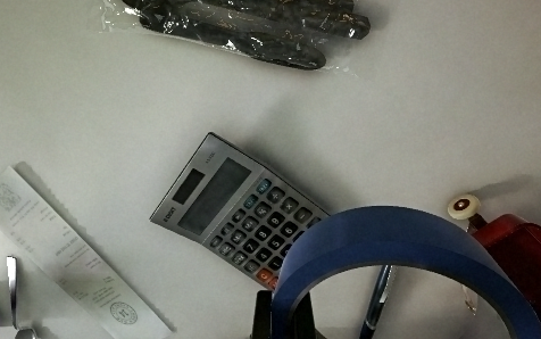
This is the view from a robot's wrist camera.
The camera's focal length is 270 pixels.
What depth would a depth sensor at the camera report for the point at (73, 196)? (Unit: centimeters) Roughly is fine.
28
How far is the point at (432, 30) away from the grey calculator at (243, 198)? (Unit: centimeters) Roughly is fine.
18
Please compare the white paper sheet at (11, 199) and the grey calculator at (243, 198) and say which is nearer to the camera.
grey calculator
